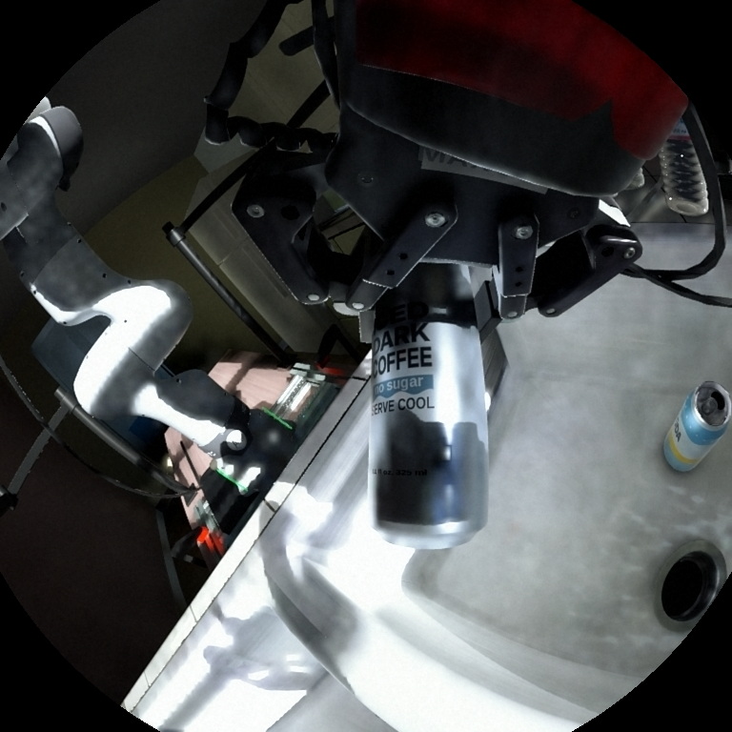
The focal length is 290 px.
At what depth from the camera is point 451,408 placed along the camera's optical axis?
4.29 inches

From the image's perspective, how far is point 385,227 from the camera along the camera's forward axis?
8.0 centimetres

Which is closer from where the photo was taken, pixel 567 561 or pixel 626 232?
pixel 626 232

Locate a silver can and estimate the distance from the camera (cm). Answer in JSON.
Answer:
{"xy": [436, 376], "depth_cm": 11.3}

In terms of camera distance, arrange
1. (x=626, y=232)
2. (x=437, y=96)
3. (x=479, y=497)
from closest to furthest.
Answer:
1. (x=437, y=96)
2. (x=626, y=232)
3. (x=479, y=497)

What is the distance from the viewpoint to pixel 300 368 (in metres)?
0.74

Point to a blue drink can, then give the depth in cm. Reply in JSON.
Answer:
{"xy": [681, 444], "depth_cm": 17.5}

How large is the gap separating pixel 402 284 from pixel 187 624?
0.35 m

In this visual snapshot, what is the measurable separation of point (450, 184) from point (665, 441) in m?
0.42

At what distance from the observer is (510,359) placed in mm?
431

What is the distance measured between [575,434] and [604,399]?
0.07 meters

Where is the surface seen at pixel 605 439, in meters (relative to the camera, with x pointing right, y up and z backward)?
(0.334, -0.103, -0.296)

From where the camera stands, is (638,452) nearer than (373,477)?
No

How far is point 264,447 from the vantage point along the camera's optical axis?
0.47m

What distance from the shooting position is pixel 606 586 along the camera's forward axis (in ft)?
0.58

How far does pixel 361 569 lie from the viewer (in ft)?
0.79

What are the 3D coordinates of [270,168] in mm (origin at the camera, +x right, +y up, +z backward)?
(-28, 58, -68)

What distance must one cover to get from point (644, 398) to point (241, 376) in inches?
47.34

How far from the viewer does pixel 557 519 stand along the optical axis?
27.5cm
